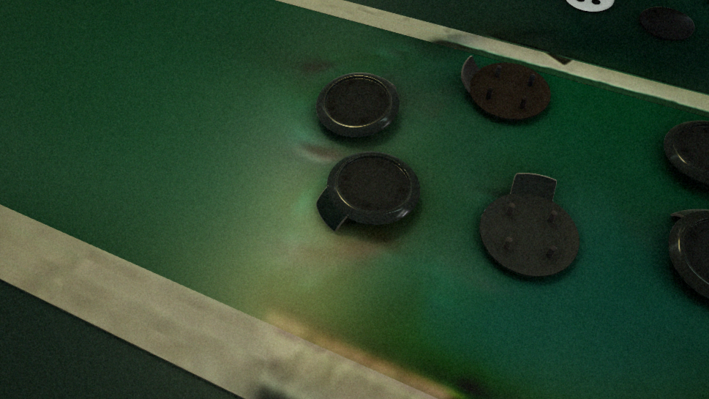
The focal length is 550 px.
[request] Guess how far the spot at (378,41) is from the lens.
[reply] roughly 66.0 cm
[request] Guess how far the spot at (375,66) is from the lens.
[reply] roughly 63.4 cm
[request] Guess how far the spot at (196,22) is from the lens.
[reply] roughly 68.8 cm
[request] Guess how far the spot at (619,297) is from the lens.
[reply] roughly 46.3 cm
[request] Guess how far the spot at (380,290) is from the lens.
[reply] roughly 47.1 cm
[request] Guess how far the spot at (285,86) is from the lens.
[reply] roughly 61.8 cm
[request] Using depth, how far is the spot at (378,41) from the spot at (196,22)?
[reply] roughly 23.2 cm
